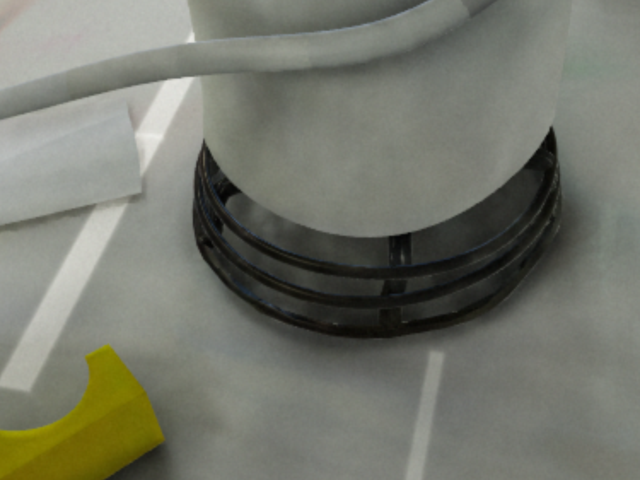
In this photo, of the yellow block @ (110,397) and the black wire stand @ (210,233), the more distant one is the black wire stand.
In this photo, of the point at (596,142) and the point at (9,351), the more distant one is the point at (596,142).
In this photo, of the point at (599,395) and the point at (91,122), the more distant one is the point at (91,122).
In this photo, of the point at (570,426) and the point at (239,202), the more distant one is the point at (239,202).
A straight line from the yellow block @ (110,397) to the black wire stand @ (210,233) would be 9.1 centimeters long.
